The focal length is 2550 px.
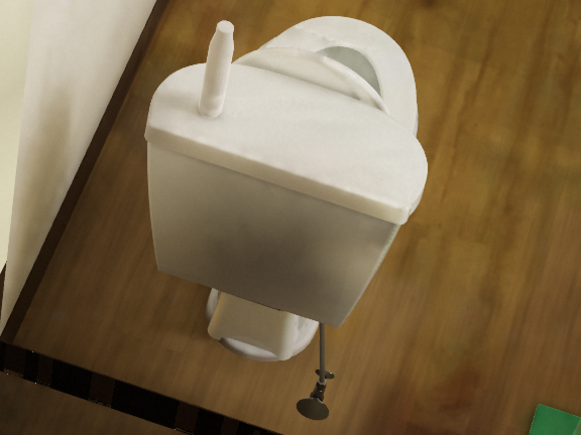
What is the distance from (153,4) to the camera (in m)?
5.332

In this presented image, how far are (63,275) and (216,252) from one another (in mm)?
636

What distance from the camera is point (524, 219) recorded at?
5.265m

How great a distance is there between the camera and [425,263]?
16.913 feet

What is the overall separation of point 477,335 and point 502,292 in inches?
4.97

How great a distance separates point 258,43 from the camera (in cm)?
545.2

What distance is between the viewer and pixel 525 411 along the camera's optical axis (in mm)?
4968

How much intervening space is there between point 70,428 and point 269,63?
0.876m

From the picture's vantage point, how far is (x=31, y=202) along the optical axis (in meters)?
4.636

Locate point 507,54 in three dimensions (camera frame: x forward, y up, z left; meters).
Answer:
(5.540, 0.354, -0.472)

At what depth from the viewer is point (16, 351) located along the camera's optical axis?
15.706 ft

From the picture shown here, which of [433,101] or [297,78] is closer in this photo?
[297,78]

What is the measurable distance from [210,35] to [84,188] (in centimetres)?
51.1

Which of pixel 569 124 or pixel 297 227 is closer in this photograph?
pixel 297 227

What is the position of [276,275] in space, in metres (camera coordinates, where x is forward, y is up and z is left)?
(4.453, -0.101, 0.024)

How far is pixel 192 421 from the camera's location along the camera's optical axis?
188.82 inches

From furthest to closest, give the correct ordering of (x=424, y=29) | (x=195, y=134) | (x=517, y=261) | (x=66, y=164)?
(x=424, y=29) → (x=517, y=261) → (x=66, y=164) → (x=195, y=134)

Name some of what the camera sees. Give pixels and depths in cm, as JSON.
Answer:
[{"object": "toilet tank lid", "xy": [345, 140], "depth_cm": 427.8}, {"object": "slim white bottle", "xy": [221, 56], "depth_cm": 414.4}]
